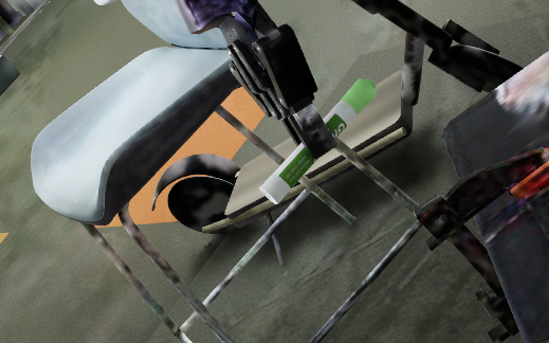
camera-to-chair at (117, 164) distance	2.0 metres
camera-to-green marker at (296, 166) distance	0.9 metres
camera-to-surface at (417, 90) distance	2.7 metres
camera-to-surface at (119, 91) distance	2.4 metres
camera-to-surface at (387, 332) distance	2.3 metres
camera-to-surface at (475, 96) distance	2.8 metres
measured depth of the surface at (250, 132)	2.6 metres
